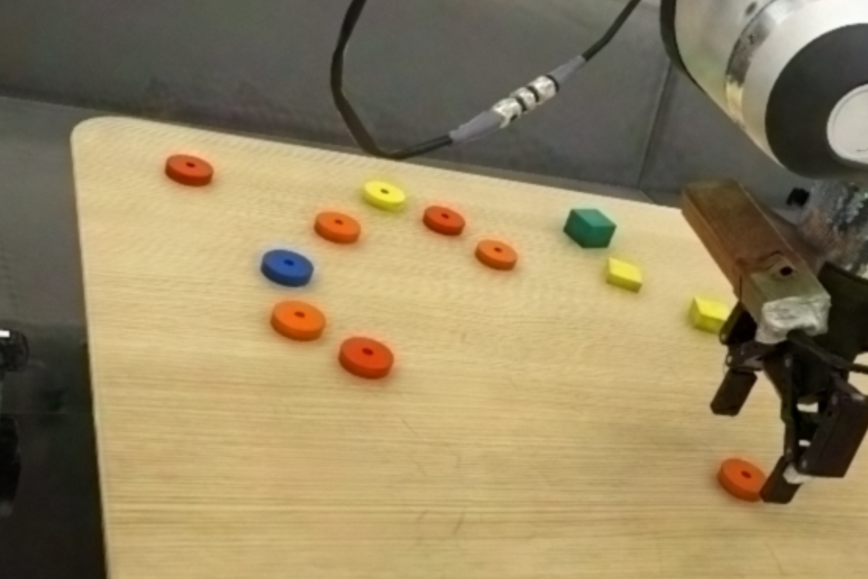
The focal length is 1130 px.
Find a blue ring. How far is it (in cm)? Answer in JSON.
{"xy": [291, 275], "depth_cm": 81.2}
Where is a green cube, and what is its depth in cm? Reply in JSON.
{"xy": [586, 228], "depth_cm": 104.6}
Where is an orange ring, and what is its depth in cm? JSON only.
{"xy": [743, 486], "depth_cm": 78.0}
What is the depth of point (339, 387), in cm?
73.3
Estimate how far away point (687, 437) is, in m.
0.829
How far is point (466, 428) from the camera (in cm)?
74.3
